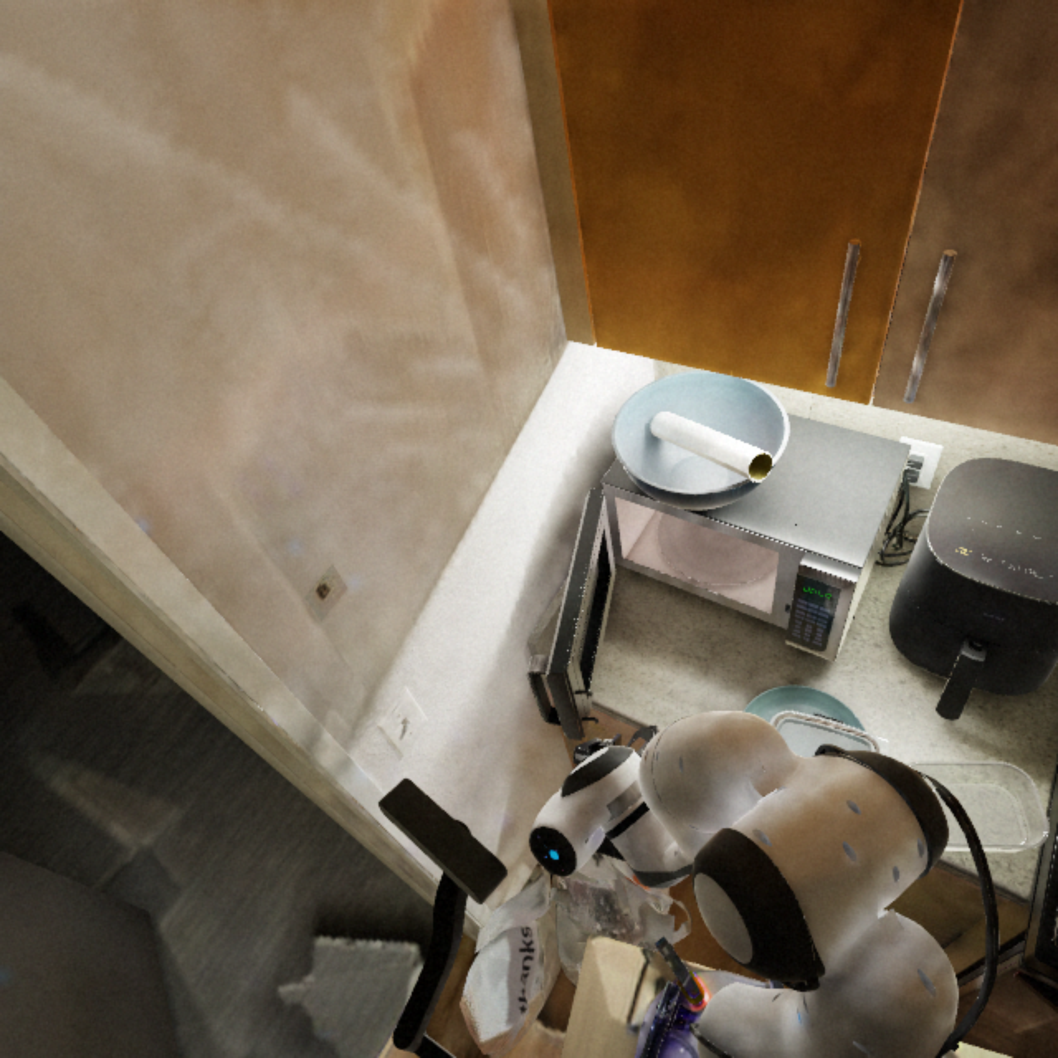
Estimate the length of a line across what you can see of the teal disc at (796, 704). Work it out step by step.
Real size ~ 17.0 cm
Edge pixels: (750, 700), (851, 709)
Apparent size = sqrt((851 - 750)**2 + (709 - 700)**2) = 101 px
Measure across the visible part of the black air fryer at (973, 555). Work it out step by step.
Real size ~ 37.7 cm
Edge pixels: (973, 459), (973, 689)
Apparent size = 689 - 459 = 230 px
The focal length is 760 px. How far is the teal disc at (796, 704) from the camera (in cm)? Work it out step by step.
Depth = focal length * real size / apparent size = 760 * 17.0 / 101 = 127.9 cm
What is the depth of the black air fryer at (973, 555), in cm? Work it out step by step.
Depth = focal length * real size / apparent size = 760 * 37.7 / 230 = 124.6 cm
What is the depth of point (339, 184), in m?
0.715
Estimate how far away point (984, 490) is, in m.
1.230
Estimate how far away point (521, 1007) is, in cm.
167.7
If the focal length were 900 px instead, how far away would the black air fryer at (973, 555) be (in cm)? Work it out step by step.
Depth = focal length * real size / apparent size = 900 * 37.7 / 230 = 147.5 cm
